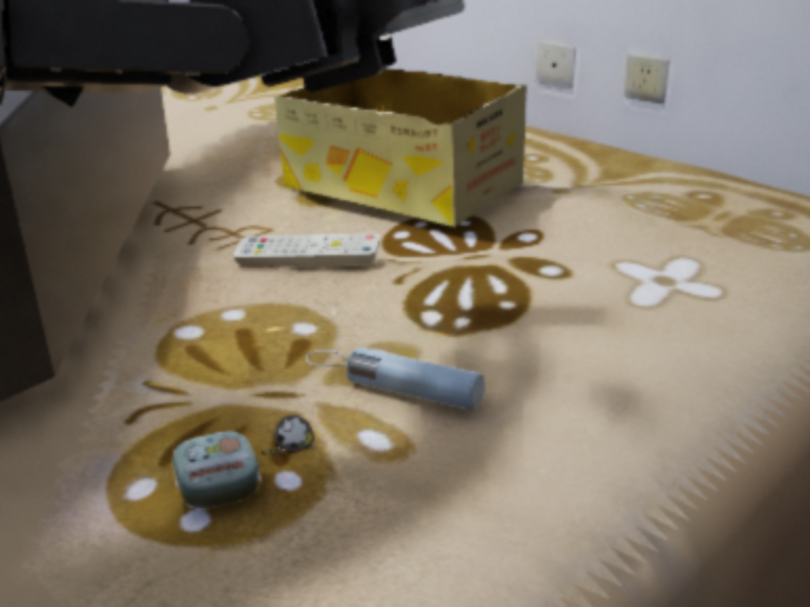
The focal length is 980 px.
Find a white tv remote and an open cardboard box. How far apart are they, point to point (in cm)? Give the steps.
White tv remote: pixel (346, 251), depth: about 97.4 cm
Open cardboard box: pixel (391, 123), depth: about 102.1 cm
Difference in the image plane: about 14.5 cm
Depth difference = 102.1 - 97.4 = 4.7 cm
Total distance = sqrt(difference in the image plane^2 + depth difference^2) = sqrt(14.5^2 + 4.7^2) = 15.2 cm
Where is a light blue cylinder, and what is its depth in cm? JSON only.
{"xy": [460, 382], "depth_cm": 75.9}
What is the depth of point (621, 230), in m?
1.000
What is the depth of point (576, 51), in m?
2.069
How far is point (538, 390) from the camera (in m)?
0.772
